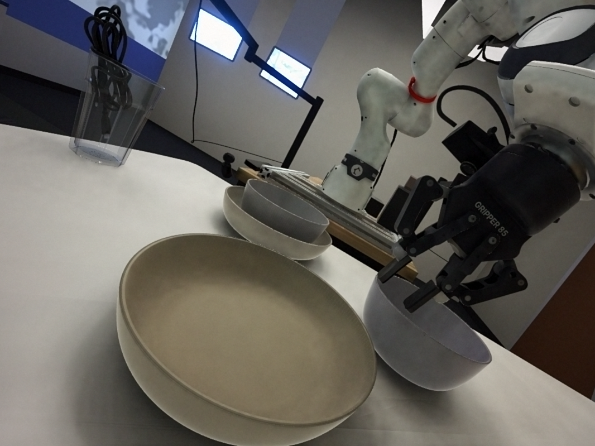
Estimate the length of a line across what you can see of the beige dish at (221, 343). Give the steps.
True size ≈ 19.5 cm
Edge pixels: (119, 283), (362, 404)
Size in the image = √((362 - 119)² + (404 - 283)²) = 271 px
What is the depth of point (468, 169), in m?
0.317
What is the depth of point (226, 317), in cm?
25.8
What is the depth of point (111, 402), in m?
0.156
